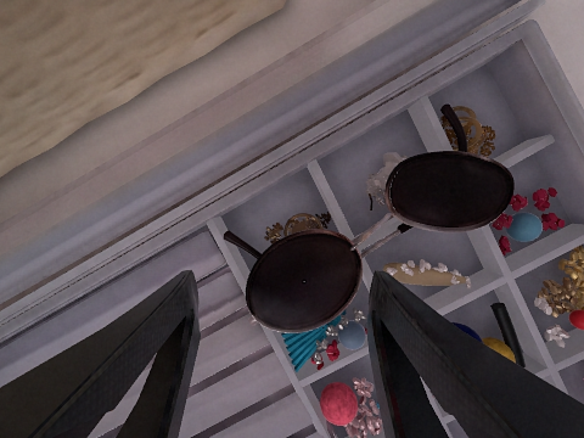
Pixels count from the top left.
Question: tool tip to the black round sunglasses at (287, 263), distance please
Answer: ~25 millimeters

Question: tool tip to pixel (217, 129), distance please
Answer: ~58 millimeters

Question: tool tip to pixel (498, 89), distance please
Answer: ~142 millimeters

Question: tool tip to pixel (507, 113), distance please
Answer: ~139 millimeters

